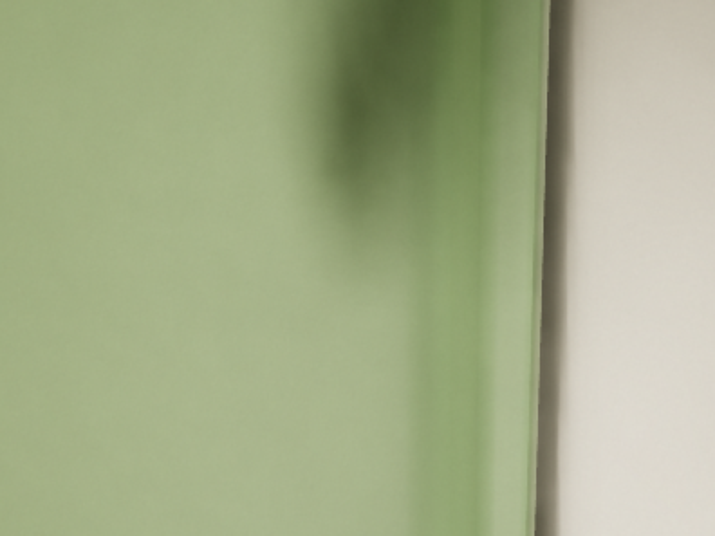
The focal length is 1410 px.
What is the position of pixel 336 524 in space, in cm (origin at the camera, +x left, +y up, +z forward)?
(0.3, -3.1, 16.9)

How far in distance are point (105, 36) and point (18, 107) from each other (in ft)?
0.046

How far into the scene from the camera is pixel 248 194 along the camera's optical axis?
0.158 metres

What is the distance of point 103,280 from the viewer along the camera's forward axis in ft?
0.546

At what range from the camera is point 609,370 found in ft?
0.513

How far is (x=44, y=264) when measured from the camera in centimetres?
16.8

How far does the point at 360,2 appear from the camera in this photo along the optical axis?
5.82 inches

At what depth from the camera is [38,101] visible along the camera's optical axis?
0.529 ft

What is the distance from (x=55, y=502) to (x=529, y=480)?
2.58 inches

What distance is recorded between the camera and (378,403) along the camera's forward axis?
16.3 centimetres

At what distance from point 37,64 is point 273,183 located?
30 mm

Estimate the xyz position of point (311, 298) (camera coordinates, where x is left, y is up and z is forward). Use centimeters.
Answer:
(0.5, -0.4, 16.0)

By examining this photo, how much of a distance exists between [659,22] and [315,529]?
72mm

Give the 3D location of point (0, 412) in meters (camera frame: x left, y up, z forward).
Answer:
(0.044, -0.018, 0.177)

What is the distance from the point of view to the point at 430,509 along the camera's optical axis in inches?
6.47

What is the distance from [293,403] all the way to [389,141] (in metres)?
0.034

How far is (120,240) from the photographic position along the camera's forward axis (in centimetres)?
16.4
